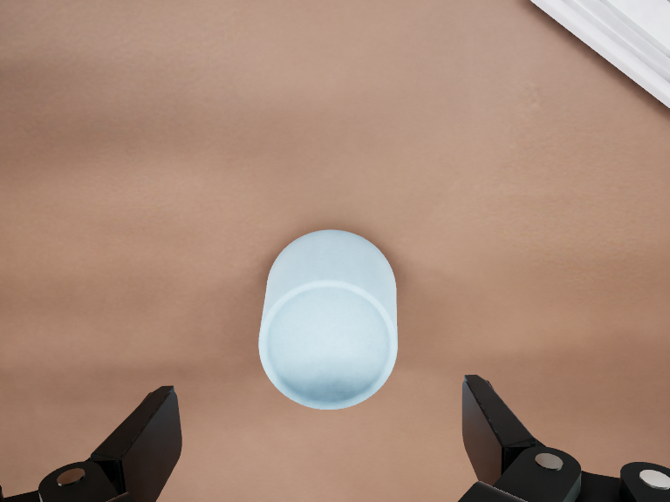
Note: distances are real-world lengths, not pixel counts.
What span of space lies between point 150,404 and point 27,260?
0.198 m

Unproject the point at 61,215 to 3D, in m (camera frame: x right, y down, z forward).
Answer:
(-0.155, -0.020, 0.279)

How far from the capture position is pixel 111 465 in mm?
113

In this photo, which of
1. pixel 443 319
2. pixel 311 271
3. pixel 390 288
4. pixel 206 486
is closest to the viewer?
pixel 311 271

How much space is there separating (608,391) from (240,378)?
0.727ft

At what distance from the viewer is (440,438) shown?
30.3cm

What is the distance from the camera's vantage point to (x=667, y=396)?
0.967 feet

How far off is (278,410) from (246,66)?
200 millimetres

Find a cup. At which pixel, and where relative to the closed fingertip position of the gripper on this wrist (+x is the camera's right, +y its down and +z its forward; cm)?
(351, 338), offset (1.1, -1.0, 4.4)

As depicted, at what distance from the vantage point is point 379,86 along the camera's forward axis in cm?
26.2

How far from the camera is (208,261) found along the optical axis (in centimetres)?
28.3

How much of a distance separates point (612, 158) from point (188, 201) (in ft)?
0.772

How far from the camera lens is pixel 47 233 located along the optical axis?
28.1cm

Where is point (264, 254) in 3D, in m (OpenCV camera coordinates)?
(-0.040, 0.002, 0.282)

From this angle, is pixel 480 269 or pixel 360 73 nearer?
pixel 360 73

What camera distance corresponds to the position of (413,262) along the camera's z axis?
28.1 cm

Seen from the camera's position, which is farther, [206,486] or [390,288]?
[206,486]

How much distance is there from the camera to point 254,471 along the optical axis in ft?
1.017
